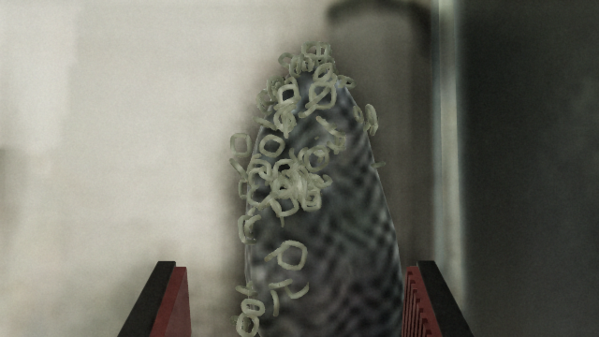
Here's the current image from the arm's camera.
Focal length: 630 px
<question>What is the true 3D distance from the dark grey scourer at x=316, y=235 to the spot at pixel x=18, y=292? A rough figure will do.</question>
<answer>9 cm</answer>
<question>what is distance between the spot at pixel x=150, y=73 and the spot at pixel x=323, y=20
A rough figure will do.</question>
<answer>6 cm</answer>
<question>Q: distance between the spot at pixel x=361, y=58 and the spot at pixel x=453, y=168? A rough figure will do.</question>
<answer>5 cm</answer>
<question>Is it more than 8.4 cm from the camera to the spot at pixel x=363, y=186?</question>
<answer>yes</answer>
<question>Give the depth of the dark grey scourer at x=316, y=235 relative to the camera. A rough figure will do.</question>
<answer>18 cm</answer>
